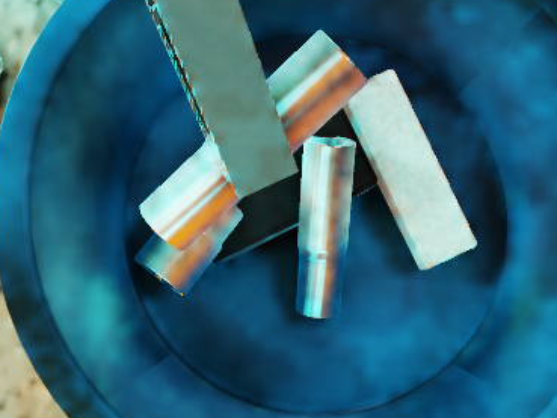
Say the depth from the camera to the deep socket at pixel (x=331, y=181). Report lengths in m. ~0.36 metres
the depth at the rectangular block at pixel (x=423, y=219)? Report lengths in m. ~0.38 metres
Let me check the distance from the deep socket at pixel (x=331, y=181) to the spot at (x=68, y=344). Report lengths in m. ~0.12 metres
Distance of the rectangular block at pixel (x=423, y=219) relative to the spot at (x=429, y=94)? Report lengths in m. ~0.07 metres
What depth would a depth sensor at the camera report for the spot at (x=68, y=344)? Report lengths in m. ~0.31 metres
